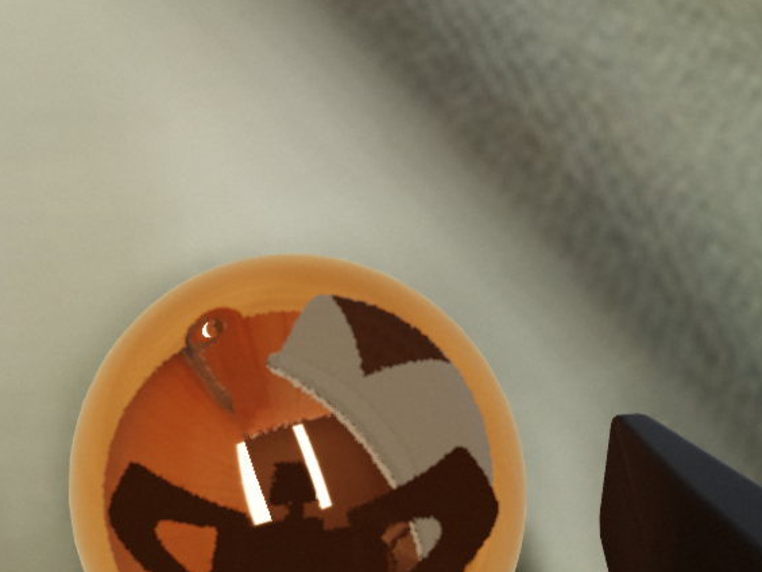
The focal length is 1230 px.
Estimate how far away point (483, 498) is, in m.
0.110
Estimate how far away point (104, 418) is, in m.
0.116
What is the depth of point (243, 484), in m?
0.105
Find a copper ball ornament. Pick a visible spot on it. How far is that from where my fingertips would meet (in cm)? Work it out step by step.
Where the fingertips would meet: at (268, 479), depth: about 11.3 cm
Copper ball ornament: at (265, 521), depth: about 10.4 cm
Forward = object depth - fingertip depth = 10.4 - 11.3 = -0.9 cm
Right of the fingertips: about -0.1 cm
Down from the fingertips: about 0.1 cm
Distance = sqrt(forward^2 + right^2 + down^2) = sqrt((-0.9)^2 + (-0.1)^2 + 0.1^2) = 0.9 cm
